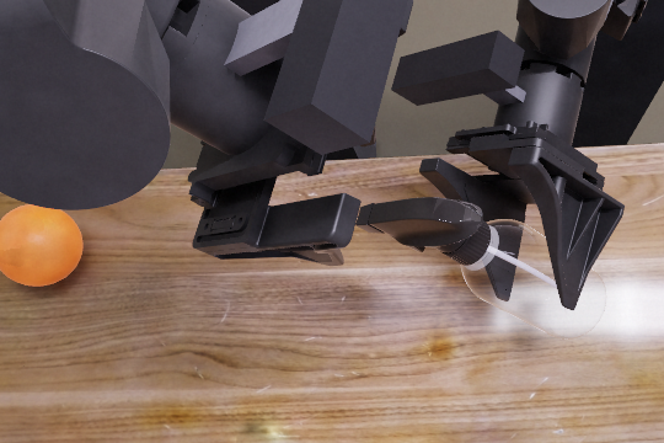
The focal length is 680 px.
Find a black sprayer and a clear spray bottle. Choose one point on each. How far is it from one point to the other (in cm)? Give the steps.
Black sprayer: pixel (415, 218), depth ~ 41.6 cm
Clear spray bottle: pixel (517, 284), depth ~ 44.7 cm
Gap across the image ~ 8.0 cm
Depth gap = 44.7 - 41.6 = 3.1 cm
Total distance = sqrt(gap across the image**2 + depth gap**2) = sqrt(8.0**2 + 3.1**2) = 8.6 cm
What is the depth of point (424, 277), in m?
0.622
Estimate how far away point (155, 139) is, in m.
0.201
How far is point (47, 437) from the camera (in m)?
0.623
